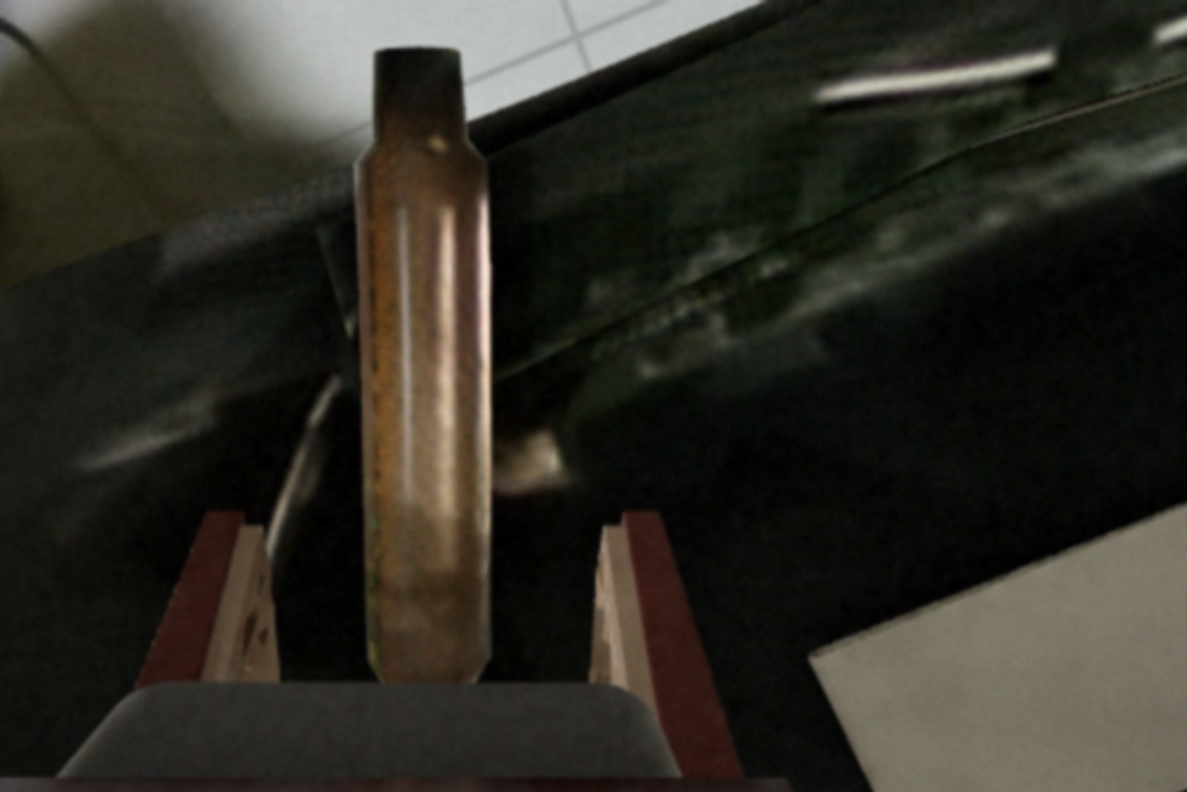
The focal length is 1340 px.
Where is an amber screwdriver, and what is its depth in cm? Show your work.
Pixel: (413, 307)
Opposite edges: (361, 364), (489, 364)
Apparent span = 489 - 361 = 128 px
Real span: about 1.3 cm
Distance = focal length * real span / apparent span = 1340 * 1.3 / 128 = 13.6 cm
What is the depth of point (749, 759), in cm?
16.2
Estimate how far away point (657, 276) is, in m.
0.149
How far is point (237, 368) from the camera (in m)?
0.169
